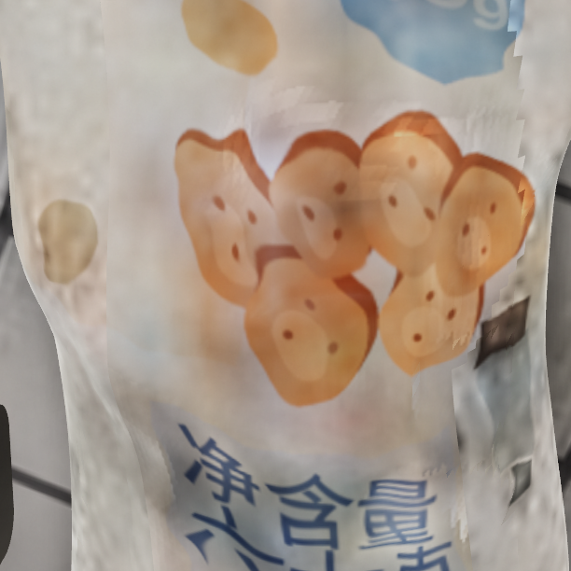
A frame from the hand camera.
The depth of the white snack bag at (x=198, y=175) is 15.6 cm.
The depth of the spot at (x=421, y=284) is 14.8 cm.
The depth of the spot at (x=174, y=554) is 17.1 cm.
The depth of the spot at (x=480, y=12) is 15.1 cm.
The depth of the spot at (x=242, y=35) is 15.3 cm.
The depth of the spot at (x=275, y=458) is 15.2 cm.
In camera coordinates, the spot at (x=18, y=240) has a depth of 17.7 cm.
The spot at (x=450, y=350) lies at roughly 15.3 cm from the camera.
